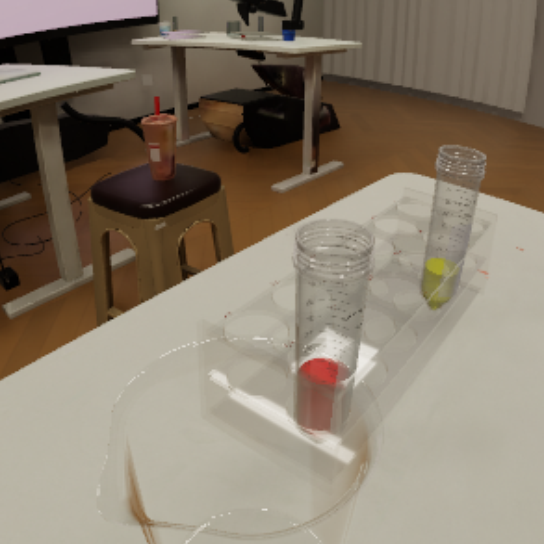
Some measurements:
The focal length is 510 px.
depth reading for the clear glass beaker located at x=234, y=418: 18.5 cm.
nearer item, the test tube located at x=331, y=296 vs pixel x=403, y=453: The test tube located at x=331, y=296.
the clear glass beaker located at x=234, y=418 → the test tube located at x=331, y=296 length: 5.8 cm.
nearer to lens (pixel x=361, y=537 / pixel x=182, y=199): Pixel x=361, y=537.
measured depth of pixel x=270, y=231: 202.7 cm.
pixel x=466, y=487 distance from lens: 22.7 cm.
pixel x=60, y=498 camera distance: 21.8 cm.
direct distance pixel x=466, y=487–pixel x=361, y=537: 6.2 cm.
